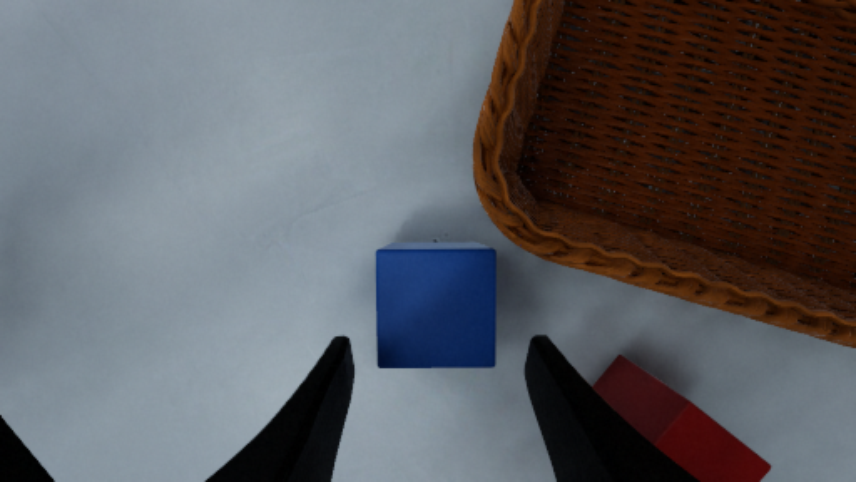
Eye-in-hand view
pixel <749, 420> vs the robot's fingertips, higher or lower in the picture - lower
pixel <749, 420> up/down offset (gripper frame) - 80 millimeters down
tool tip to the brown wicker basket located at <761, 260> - 179 millimeters
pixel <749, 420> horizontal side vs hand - right
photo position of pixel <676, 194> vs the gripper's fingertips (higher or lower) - higher
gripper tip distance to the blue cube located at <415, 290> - 26 millimeters
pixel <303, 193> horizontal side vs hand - left
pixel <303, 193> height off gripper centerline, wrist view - 37 millimeters up
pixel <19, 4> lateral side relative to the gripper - left
